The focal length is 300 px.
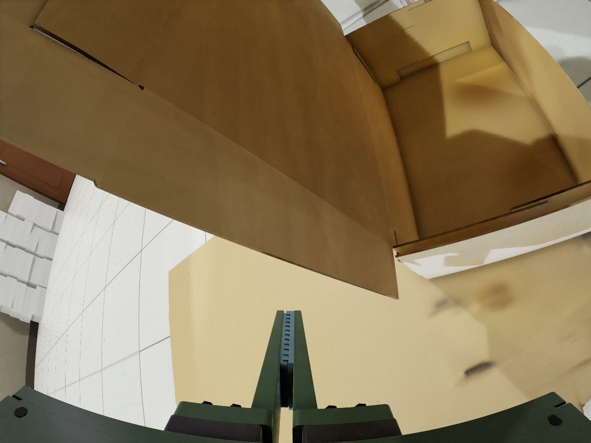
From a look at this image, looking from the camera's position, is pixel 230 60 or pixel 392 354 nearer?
pixel 230 60

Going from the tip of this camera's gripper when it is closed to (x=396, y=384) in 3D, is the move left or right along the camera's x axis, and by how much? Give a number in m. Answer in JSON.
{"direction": "right", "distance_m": 0.100}

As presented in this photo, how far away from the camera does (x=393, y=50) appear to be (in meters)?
0.339

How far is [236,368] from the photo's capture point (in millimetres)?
372

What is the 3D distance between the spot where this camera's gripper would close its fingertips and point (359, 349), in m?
0.173

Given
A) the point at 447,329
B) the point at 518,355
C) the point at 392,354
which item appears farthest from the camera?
the point at 392,354

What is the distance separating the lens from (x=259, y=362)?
13.88 inches

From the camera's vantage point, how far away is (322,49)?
0.233 metres

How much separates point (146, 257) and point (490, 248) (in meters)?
0.808

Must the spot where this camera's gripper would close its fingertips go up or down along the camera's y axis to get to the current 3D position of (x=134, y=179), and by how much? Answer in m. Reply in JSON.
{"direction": "up", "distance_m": 0.068}

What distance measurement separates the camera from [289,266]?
38.4 cm

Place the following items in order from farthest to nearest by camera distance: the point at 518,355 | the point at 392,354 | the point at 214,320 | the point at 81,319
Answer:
the point at 81,319, the point at 214,320, the point at 392,354, the point at 518,355

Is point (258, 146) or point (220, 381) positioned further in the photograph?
point (220, 381)

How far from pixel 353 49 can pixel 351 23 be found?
143 millimetres

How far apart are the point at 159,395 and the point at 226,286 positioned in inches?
13.39

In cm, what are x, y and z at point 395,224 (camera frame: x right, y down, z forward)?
(7.7, 0.3, 22.3)

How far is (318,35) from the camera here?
24.0cm

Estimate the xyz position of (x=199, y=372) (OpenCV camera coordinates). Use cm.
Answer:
(-14.9, 23.6, 41.0)

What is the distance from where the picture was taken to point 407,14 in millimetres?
289

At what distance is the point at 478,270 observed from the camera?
0.243 meters

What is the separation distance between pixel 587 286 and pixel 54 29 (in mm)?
365

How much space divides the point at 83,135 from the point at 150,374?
68.3 centimetres

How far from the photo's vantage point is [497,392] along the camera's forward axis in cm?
18.7

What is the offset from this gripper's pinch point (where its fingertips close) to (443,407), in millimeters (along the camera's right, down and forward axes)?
(137, 112, 65)

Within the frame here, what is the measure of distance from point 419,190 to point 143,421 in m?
0.731

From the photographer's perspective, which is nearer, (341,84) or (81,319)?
(341,84)

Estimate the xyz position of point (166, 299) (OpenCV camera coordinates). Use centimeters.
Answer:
(-29.2, 17.8, 62.2)
